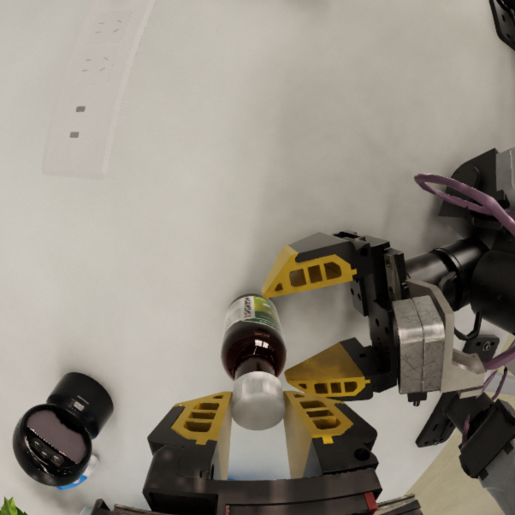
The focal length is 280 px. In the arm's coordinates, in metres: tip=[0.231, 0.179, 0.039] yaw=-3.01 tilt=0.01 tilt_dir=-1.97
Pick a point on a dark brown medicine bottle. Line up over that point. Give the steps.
Dark brown medicine bottle: at (244, 351)
Where the gripper would land: (255, 358)
Offset right in the picture ≈ -0.007 m
Offset up in the picture ≈ 0.014 m
Picture right, in the arm's axes = (cos(yaw), sin(yaw)) = (cos(-3.01), sin(-3.01)) = (-0.991, -0.131)
Picture up, in the arm's axes = (-sin(yaw), cos(yaw)) = (0.131, -0.991)
Move = offset right × picture right + offset up × picture up = -0.007 × (-0.991, -0.131) + 0.014 × (0.131, -0.991) = (0.009, -0.013) m
New position = tip + move = (0.231, 0.179) + (0.009, -0.013) = (0.240, 0.166) m
Length of the move = √(0.009² + (-0.013)²) = 0.016 m
Lined up before moving (within 0.02 m)? 0.016 < 0.02, so yes
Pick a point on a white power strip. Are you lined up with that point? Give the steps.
White power strip: at (84, 133)
Where the gripper would land: (255, 358)
Offset right in the picture ≈ -0.162 m
Offset up in the picture ≈ 0.182 m
Picture right, in the arm's axes = (cos(yaw), sin(yaw)) = (cos(-3.01), sin(-3.01)) = (-0.991, -0.131)
Picture up, in the arm's axes = (-sin(yaw), cos(yaw)) = (0.131, -0.991)
Move = offset right × picture right + offset up × picture up = -0.162 × (-0.991, -0.131) + 0.182 × (0.131, -0.991) = (0.184, -0.159) m
New position = tip + move = (0.231, 0.179) + (0.184, -0.159) = (0.415, 0.020) m
Length of the move = √(0.184² + (-0.159)²) = 0.243 m
Lined up (within 0.02 m)? 0.243 ≥ 0.02, so no
